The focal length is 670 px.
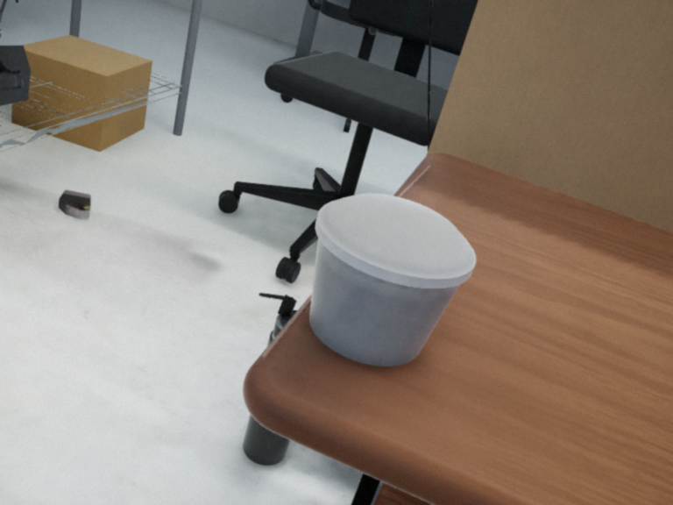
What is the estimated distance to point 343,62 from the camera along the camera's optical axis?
1.83m

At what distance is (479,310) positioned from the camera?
0.35 meters

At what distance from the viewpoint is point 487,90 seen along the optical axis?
57.6 cm

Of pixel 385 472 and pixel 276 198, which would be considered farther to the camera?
pixel 276 198

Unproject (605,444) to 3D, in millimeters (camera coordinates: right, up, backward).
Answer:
(112, -80, -281)

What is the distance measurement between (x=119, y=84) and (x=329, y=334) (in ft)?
6.42

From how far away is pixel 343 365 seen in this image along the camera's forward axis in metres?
0.28

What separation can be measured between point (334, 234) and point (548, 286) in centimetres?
18.9

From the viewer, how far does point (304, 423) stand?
25.2 centimetres

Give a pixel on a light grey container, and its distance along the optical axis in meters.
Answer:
[420, 258], 0.261 meters

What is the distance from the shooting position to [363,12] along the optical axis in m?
1.90

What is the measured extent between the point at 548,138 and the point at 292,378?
39.5 cm

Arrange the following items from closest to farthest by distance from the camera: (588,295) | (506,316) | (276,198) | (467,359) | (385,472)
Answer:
1. (385,472)
2. (467,359)
3. (506,316)
4. (588,295)
5. (276,198)

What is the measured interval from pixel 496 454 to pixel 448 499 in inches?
1.12

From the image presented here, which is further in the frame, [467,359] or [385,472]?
[467,359]

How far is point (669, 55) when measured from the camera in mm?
522

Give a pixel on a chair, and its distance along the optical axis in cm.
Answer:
(318, 83), 158.2 cm

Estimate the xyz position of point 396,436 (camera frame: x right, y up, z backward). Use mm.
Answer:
(23, -69, -252)

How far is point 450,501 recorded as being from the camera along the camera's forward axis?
0.794 feet
